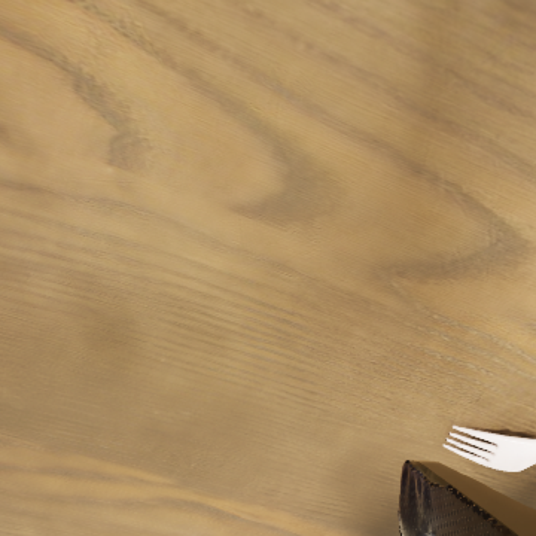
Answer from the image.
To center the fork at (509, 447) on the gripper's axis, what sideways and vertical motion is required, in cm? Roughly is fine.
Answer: 16 to the right; 13 down
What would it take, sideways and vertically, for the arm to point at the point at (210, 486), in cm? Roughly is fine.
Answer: 0 to the right; 17 down
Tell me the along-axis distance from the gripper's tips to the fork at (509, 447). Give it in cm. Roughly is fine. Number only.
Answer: 21
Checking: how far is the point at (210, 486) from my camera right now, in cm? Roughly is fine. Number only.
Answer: 43
